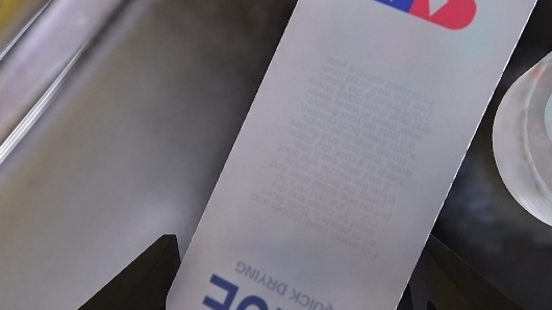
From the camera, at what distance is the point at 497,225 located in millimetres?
114

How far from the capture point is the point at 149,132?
0.128 meters

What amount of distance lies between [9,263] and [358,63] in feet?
0.344

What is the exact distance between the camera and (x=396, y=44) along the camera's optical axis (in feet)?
0.324

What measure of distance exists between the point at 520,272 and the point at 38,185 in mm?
124

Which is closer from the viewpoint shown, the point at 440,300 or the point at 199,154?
the point at 440,300

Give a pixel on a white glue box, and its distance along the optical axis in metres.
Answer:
(328, 172), 0.099 metres

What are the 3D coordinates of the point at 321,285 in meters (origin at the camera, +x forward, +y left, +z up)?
(0.098, -0.009, -0.026)

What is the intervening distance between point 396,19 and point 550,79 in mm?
45

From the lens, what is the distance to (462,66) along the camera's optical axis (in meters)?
0.096

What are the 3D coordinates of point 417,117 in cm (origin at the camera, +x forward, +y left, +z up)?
(9.7, -2.9, 0.8)

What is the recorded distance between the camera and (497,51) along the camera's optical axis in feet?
0.313

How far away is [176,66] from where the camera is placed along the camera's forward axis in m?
0.128

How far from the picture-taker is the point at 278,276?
0.325 feet

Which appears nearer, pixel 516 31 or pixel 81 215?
pixel 516 31

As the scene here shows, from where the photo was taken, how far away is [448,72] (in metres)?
0.097

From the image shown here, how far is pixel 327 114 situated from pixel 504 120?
41mm
